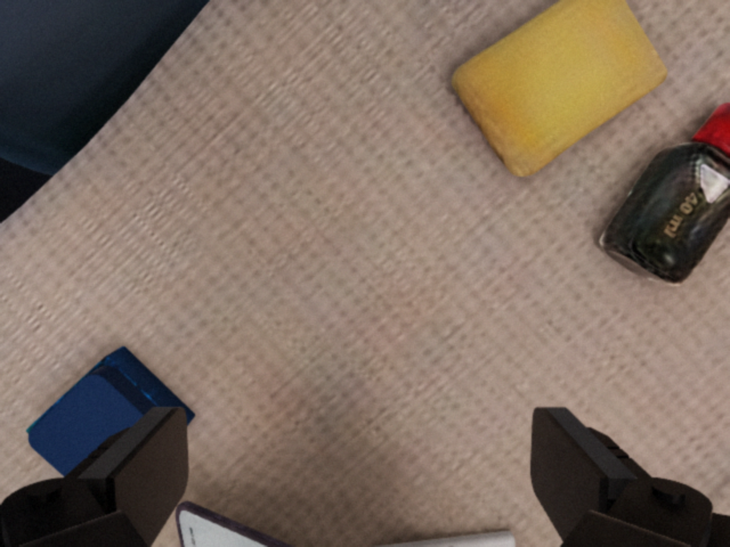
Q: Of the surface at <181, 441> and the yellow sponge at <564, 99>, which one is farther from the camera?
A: The yellow sponge at <564, 99>
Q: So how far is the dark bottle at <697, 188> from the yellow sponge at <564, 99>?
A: ~90 millimetres
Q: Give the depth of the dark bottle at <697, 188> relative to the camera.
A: ~296 millimetres
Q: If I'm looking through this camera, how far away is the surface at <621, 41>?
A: ~293 millimetres
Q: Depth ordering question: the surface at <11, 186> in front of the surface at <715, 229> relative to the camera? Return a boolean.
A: False
